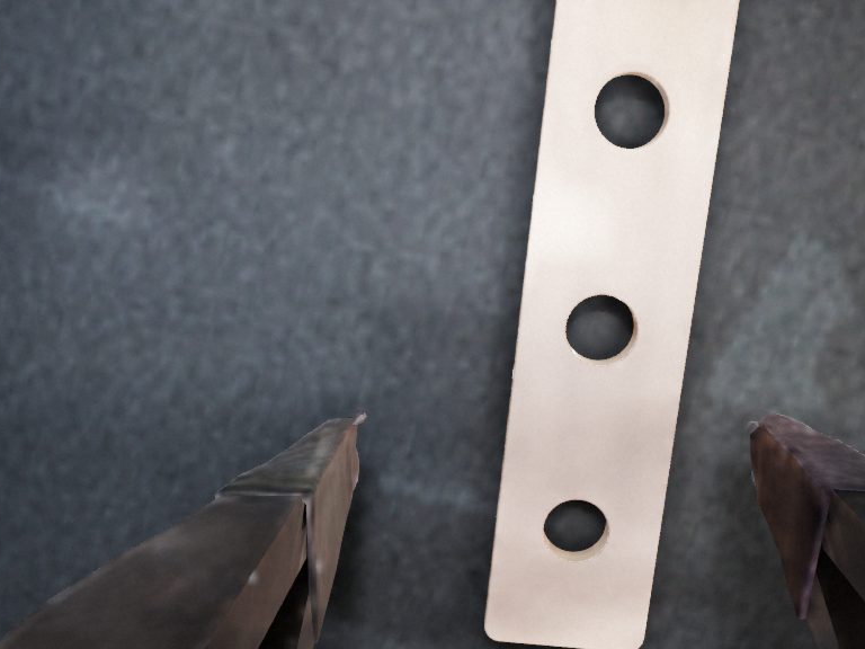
the wooden block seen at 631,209 distance to camera (mm):
163
point 705,408 or point 21,81 nearest fingertips:
point 705,408
point 14,371 separation from fingertips (mm):
95
L/R of the wooden block w.r.t. gripper:
right
